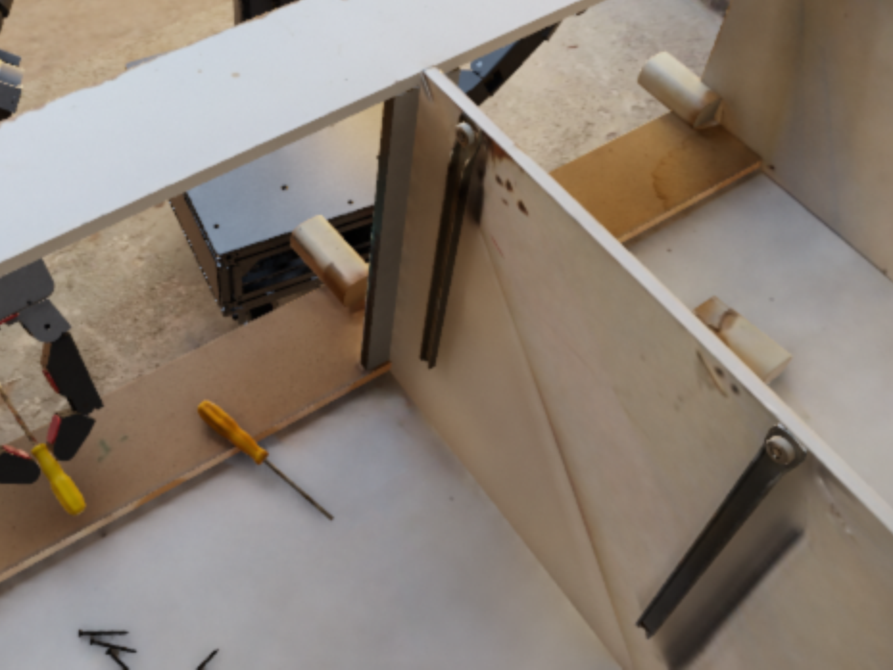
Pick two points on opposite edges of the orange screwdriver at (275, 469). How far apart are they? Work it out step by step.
True span ≈ 19.9 cm
Endpoints: (199, 404), (332, 518)
Span in pixels = √((332 - 199)² + (518 - 404)²) = 175 px
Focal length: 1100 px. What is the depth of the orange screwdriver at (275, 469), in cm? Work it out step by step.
Depth = focal length · true span / span in pixels = 1100 · 19.9 / 175 = 125.1 cm
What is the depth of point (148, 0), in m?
2.91
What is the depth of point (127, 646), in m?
1.16
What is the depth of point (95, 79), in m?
2.74
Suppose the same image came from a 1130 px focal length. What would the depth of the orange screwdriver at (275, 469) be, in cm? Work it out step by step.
Depth = focal length · true span / span in pixels = 1130 · 19.9 / 175 = 128.5 cm
